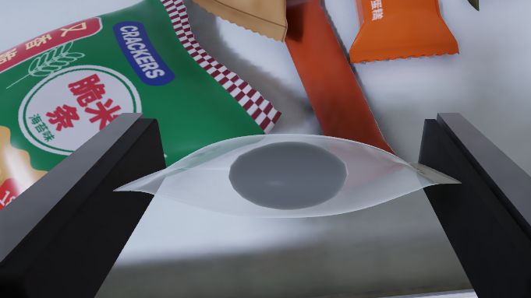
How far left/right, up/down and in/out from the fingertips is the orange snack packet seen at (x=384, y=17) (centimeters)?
Estimate: 4.1 cm right, 0.6 cm up and 13.5 cm forward.
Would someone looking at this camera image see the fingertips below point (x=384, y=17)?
Yes.
